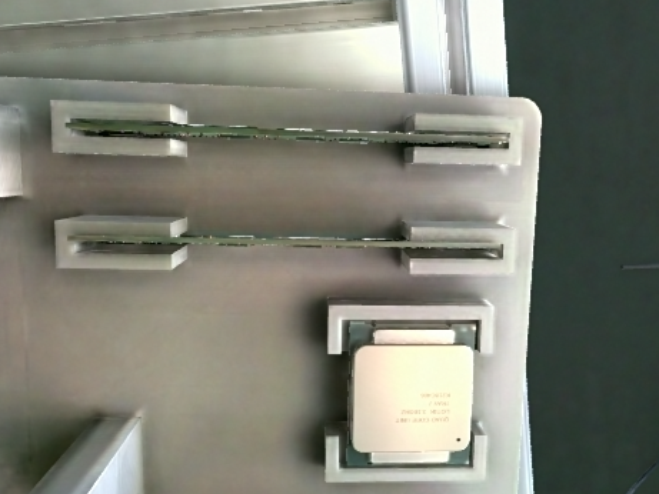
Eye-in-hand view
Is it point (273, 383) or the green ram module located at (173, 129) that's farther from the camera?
Point (273, 383).
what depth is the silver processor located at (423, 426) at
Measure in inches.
8.7 inches.
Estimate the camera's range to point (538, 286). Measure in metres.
1.088 metres.
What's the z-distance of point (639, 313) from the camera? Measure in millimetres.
1096 millimetres.
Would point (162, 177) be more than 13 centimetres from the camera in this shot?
Yes.
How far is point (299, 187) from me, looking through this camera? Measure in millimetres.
226 millimetres.
